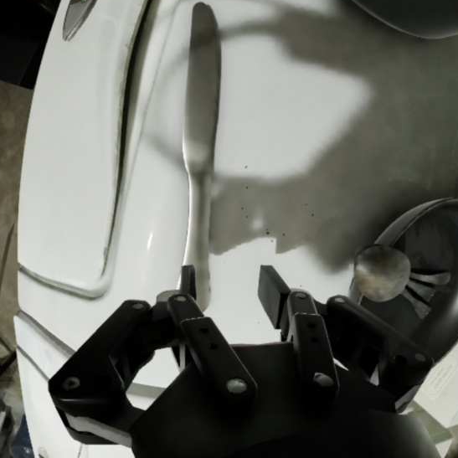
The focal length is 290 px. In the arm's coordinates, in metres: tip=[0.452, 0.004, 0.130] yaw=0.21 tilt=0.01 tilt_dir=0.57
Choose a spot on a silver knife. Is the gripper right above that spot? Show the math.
Silver knife: at (203, 110)
Where the gripper would land: (217, 253)
Gap right in the picture ~ -0.013 m
Gap up in the picture ~ 0.098 m
Picture right, in the arm's axes = (cos(yaw), sin(yaw)) = (cos(0.21), sin(0.21)) = (0.978, 0.208)
Picture up, in the arm's axes = (-sin(yaw), cos(yaw)) = (-0.208, 0.978)
Move = gap right * picture right + gap up * picture up = -0.013 * (0.978, 0.208) + 0.098 * (-0.208, 0.978) = (-0.033, 0.093) m
Target = tip + move = (0.452, 0.004) + (-0.033, 0.093) = (0.419, 0.097) m
Length of the move = sqrt((-0.033)**2 + 0.093**2) = 0.099 m
Lined up (within 0.02 m)? 0.099 >= 0.02, so no
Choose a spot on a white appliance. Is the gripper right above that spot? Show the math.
White appliance: at (55, 223)
Where the gripper would land: (217, 253)
Gap right in the picture ~ -0.136 m
Gap up in the picture ~ 0.014 m
Picture right, in the arm's axes = (cos(yaw), sin(yaw)) = (cos(0.21), sin(0.21)) = (0.978, 0.208)
Picture up, in the arm's axes = (-sin(yaw), cos(yaw)) = (-0.208, 0.978)
Move = gap right * picture right + gap up * picture up = -0.136 * (0.978, 0.208) + 0.014 * (-0.208, 0.978) = (-0.136, -0.015) m
Target = tip + move = (0.452, 0.004) + (-0.136, -0.015) = (0.316, -0.011) m
Length of the move = sqrt((-0.136)**2 + (-0.015)**2) = 0.137 m
Lined up (within 0.02 m)? 0.137 >= 0.02, so no
